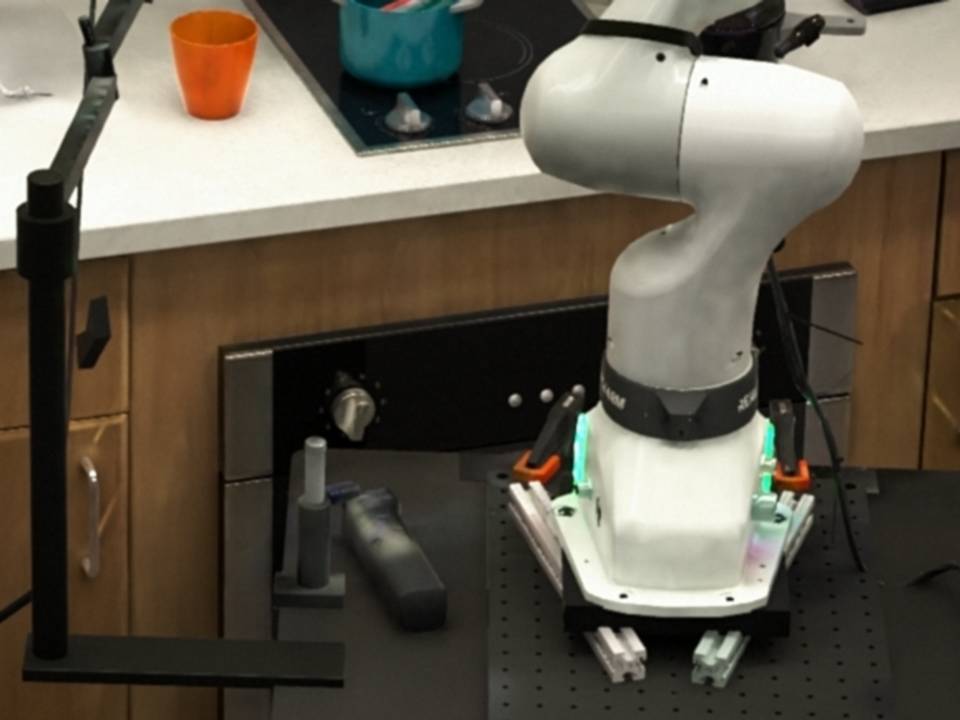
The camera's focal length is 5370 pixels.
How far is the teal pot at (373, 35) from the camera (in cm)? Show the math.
True size ≈ 10.9 cm
Opposite edges: (340, 44), (461, 44)
Size in the image = 461 - 340 = 121 px
Distance = focal length * true size / size in the image = 5370 * 10.9 / 121 = 483.7 cm
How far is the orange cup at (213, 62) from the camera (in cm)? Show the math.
True size ≈ 10.2 cm
Opposite edges: (213, 9), (213, 120)
Size in the image = 120 - 9 = 111 px
Distance = focal length * true size / size in the image = 5370 * 10.2 / 111 = 493.5 cm
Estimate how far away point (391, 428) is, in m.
4.734
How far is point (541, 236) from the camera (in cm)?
471.6
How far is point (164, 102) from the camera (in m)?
4.783
